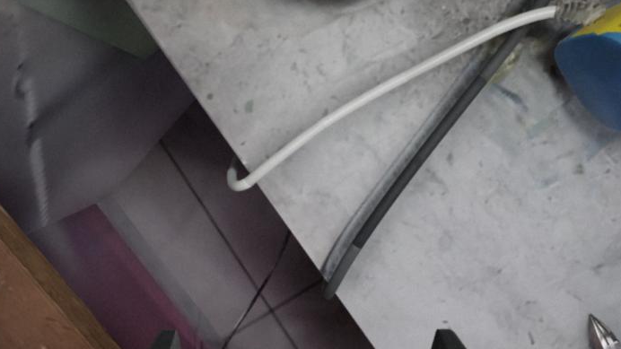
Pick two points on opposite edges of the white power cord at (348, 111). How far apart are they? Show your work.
True size ≈ 12.1 cm
Endpoints: (227, 180), (529, 10)
Size in the image = sqrt((529 - 227)^2 + (180 - 10)^2) = 347 px
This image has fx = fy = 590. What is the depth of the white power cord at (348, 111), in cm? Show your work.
Distance from the camera = focal length * true size / size in the image = 590 * 12.1 / 347 = 20.6 cm
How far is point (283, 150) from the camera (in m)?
0.198
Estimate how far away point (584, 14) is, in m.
0.179
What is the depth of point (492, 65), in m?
0.196
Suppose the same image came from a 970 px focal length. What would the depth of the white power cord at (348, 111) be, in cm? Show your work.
Distance from the camera = focal length * true size / size in the image = 970 * 12.1 / 347 = 33.8 cm
